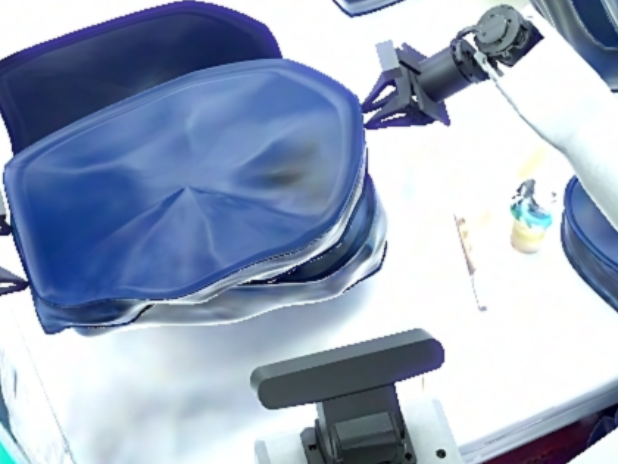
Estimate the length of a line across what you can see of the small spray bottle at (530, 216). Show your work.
Physical size ~ 6.0 cm
Endpoints: (510, 211), (551, 223)
Size in pixels = sqrt((551 - 510)**2 + (223 - 211)**2) = 43 px
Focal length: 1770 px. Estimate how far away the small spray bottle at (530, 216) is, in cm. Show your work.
Depth = focal length * physical size / size in pixels = 1770 * 6.0 / 43 = 247.0 cm
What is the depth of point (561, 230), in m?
2.641
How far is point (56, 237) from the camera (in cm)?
230.2
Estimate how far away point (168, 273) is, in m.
2.163
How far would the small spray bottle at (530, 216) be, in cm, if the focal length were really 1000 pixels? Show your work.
Depth = focal length * physical size / size in pixels = 1000 * 6.0 / 43 = 139.5 cm
